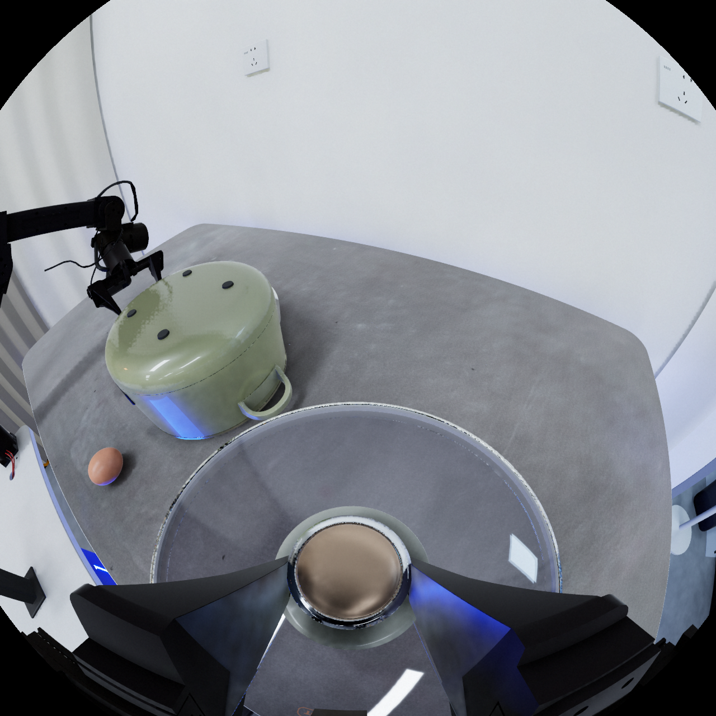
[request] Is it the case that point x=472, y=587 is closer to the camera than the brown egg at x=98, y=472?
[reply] Yes.
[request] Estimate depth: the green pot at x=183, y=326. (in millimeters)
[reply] 285mm.
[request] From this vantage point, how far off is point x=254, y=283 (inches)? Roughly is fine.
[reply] 14in.
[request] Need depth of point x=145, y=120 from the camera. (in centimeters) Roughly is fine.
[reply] 68cm.
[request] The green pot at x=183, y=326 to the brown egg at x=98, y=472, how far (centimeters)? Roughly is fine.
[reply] 23cm.
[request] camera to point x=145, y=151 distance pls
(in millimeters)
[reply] 788mm.
